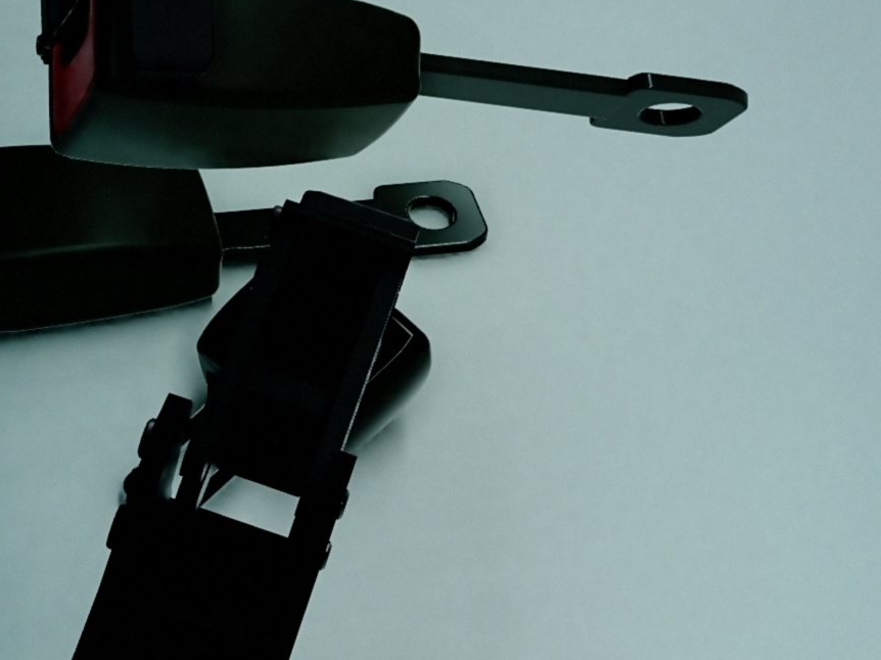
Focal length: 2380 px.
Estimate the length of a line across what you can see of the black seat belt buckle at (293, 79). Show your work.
Physical size ≈ 15.9 cm
Opposite edges: (49, 56), (730, 121)
Size in pixels = √((730 − 49)² + (121 − 56)²) = 684 px
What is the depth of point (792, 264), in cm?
70.8
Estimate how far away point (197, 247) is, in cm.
67.3
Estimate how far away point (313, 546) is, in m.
0.291
